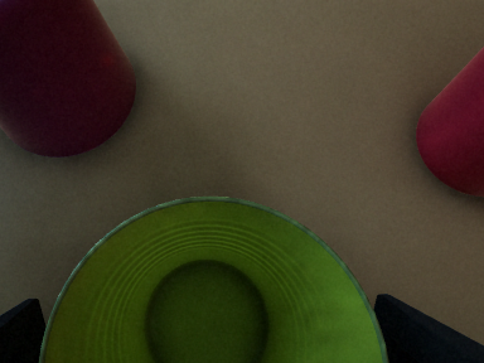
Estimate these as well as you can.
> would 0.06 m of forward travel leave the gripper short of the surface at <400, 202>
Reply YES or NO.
YES
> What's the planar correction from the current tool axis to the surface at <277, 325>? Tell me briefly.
0.030 m right and 0.031 m down should do it.
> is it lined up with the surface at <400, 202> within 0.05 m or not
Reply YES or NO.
NO
